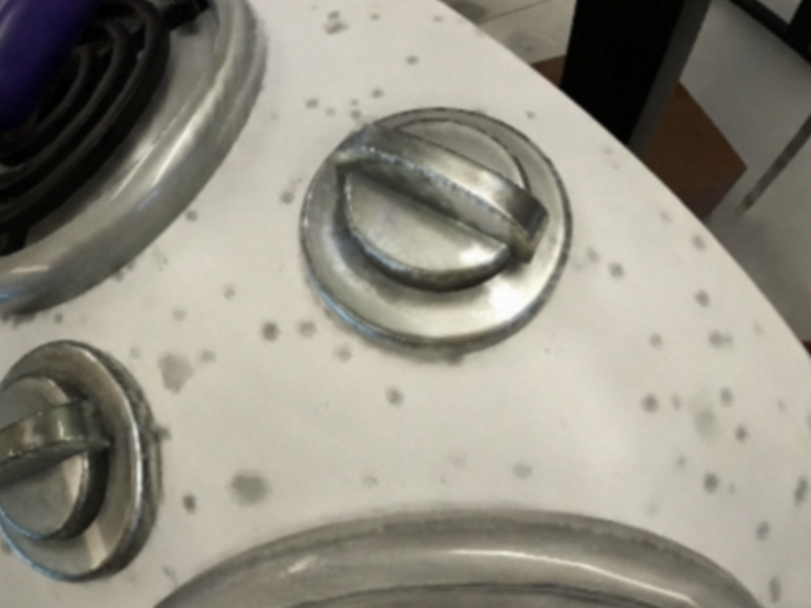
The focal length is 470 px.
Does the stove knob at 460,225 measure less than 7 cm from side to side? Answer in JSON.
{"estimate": true}

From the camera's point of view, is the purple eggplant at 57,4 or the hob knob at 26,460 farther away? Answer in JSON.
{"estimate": "purple eggplant"}

